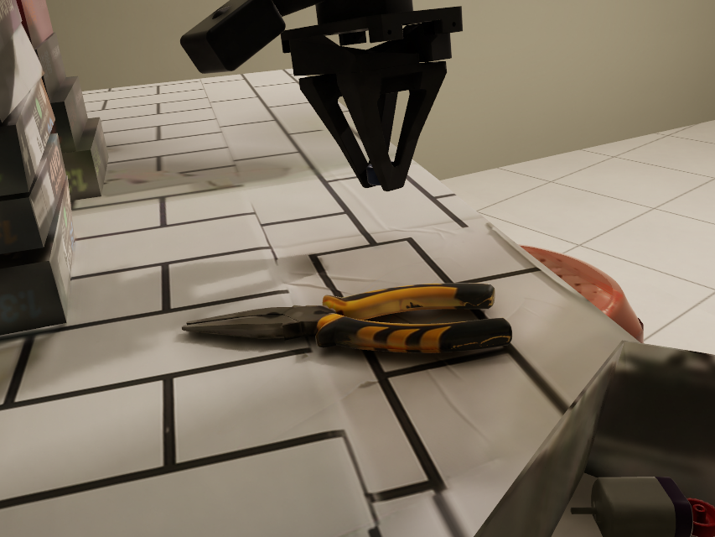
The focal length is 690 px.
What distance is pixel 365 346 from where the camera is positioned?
13.01 inches

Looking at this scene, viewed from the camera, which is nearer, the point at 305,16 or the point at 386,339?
the point at 386,339

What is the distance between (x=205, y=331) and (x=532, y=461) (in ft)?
0.70

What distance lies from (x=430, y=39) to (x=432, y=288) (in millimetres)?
142

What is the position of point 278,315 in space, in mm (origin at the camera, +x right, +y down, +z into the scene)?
(-40, 24, 353)

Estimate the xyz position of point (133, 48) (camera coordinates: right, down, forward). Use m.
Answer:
(-0.643, -0.632, 1.967)

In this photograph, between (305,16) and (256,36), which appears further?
(305,16)

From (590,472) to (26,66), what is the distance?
36.4cm

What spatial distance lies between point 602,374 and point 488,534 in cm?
8.6

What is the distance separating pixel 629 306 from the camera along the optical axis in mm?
843

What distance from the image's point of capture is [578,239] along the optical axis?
2049mm

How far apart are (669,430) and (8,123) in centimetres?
31.7

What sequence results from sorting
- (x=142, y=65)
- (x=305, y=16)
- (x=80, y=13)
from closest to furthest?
(x=80, y=13), (x=142, y=65), (x=305, y=16)

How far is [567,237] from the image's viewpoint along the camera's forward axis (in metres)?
2.06

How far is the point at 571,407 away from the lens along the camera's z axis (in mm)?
208

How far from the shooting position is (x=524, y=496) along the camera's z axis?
0.598ft

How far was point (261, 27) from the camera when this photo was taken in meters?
0.35

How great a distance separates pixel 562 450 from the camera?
206 millimetres

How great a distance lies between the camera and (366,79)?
14.81 inches

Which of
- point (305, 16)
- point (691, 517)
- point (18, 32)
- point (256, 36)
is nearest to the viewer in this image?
point (691, 517)

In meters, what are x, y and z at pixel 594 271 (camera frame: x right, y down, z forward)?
(0.303, 0.004, 0.884)

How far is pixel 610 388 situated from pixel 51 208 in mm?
312

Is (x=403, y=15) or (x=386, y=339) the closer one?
(x=386, y=339)
